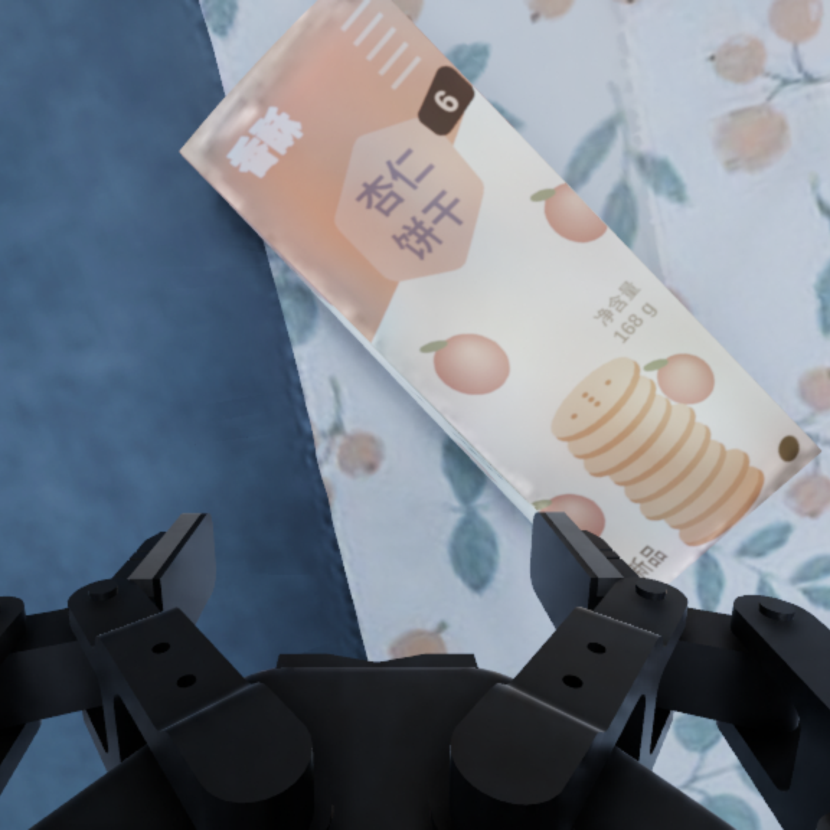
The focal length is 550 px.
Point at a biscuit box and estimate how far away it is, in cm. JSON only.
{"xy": [323, 179], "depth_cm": 19.3}
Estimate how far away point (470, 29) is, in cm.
23.6
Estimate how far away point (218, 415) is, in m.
0.257
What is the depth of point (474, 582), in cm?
25.8
